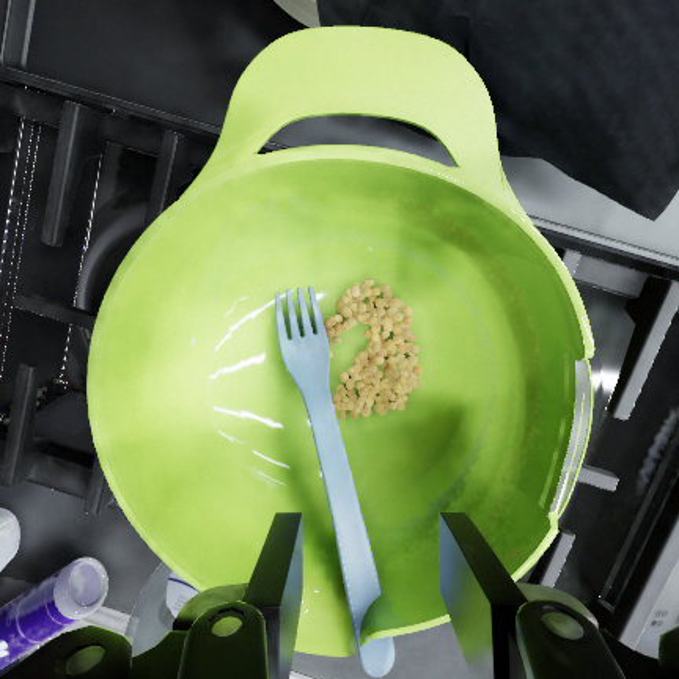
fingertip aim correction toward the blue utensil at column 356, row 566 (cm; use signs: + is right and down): [-0.1, 4.4]
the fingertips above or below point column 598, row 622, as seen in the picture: above
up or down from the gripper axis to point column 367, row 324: up
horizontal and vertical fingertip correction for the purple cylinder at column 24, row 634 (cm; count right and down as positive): [-28.4, 20.5]
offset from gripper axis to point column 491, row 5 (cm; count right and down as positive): [4.4, -17.1]
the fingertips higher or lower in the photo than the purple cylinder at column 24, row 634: higher
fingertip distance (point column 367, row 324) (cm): 12.7
